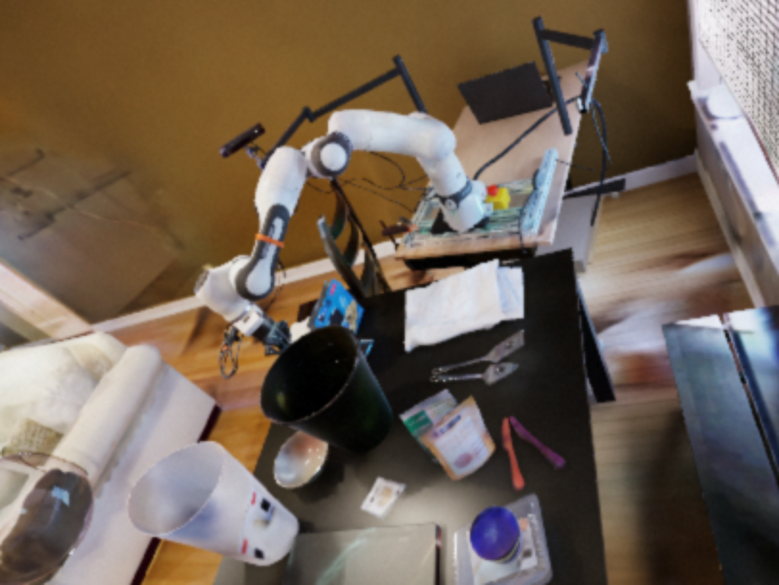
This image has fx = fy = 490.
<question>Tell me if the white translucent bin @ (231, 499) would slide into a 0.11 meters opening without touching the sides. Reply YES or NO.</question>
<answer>NO</answer>
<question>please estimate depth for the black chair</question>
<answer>The depth is 1.82 meters.</answer>
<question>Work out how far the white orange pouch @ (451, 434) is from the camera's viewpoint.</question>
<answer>The camera is 1.05 meters from the white orange pouch @ (451, 434).</answer>
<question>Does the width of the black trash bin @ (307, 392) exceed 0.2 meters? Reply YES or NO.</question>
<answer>YES</answer>
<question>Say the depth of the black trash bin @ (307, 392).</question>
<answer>Somewhere near 1.32 meters.</answer>
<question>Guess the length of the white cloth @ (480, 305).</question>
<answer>It measures roughly 0.37 meters.</answer>
